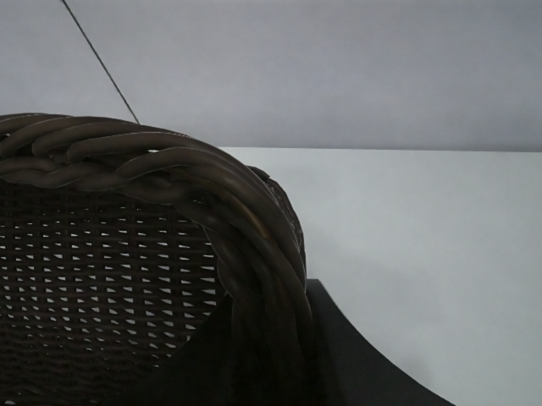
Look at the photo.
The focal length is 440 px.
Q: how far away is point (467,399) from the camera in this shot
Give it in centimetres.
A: 22.8 cm
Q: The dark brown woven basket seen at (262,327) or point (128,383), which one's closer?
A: the dark brown woven basket seen at (262,327)
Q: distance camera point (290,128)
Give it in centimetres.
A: 41.2 cm
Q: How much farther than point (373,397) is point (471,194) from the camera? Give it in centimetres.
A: 25.2 cm
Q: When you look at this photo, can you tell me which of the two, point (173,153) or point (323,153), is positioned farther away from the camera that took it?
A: point (323,153)
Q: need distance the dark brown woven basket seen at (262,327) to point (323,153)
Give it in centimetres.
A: 32.1 cm
